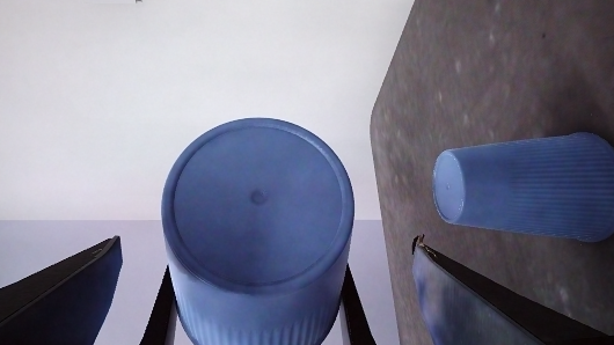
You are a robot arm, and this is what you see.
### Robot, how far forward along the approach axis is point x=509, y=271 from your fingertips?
roughly 250 millimetres

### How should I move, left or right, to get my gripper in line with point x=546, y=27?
right

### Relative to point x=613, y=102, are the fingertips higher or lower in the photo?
lower

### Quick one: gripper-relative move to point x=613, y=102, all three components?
241 millimetres to the right / 16 millimetres up / 173 millimetres forward

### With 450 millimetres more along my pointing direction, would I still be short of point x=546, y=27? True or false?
false

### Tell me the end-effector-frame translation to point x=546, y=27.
240 millimetres to the right / 66 millimetres up / 261 millimetres forward

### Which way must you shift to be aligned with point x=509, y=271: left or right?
right

